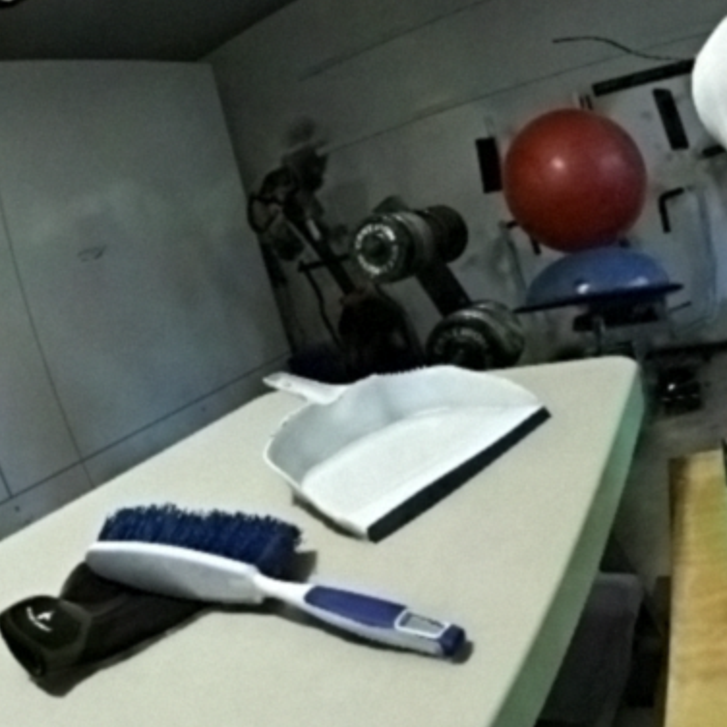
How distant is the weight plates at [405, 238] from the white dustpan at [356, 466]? approx 52 centimeters
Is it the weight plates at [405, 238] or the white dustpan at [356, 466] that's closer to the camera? The white dustpan is nearer.
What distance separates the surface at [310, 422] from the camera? It's roughly 59 centimeters from the lens.
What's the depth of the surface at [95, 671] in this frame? Its depth is about 31 centimeters.
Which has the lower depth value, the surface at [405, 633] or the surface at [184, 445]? It's the surface at [405, 633].
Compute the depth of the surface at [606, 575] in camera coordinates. The surface at [606, 575] sits about 109 centimeters away.
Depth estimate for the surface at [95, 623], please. The depth is 34 centimeters.
